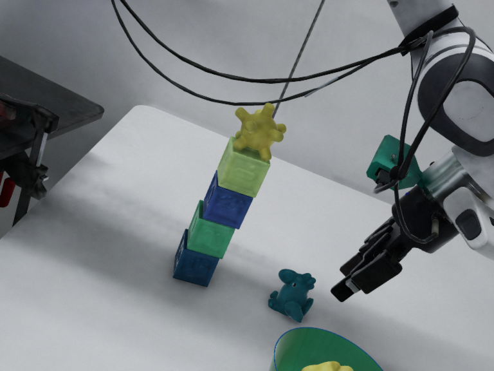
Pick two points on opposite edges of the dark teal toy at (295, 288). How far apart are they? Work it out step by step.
Real size ≈ 6.7 cm
Edge pixels: (285, 315), (301, 273)
Size in pixels = sqrt((301 - 285)^2 + (315 - 273)^2) = 45 px
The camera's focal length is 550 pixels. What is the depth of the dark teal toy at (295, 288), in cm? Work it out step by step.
Depth = focal length * real size / size in pixels = 550 * 6.7 / 45 = 81.9 cm
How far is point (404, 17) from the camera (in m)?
0.644
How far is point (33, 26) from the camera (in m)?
1.286
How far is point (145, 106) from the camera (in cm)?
131.9
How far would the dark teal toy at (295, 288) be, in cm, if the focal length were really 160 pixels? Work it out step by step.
Depth = focal length * real size / size in pixels = 160 * 6.7 / 45 = 23.8 cm
